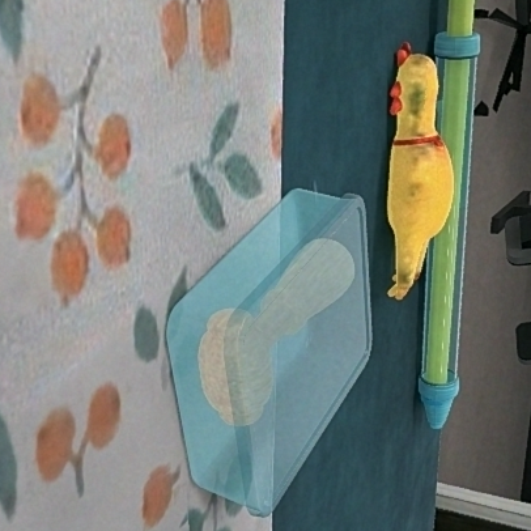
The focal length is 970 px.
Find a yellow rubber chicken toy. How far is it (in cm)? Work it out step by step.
Position in the image: (424, 175)
Endpoints: (418, 278), (424, 54)
Apparent span = sqrt((424 - 418)**2 + (278 - 54)**2) = 224 px
True span ~ 14.3 cm
Distance from the camera = focal length * true span / apparent span = 970 * 14.3 / 224 = 61.9 cm
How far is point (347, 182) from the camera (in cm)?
55.9
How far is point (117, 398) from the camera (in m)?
0.37
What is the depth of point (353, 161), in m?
0.56
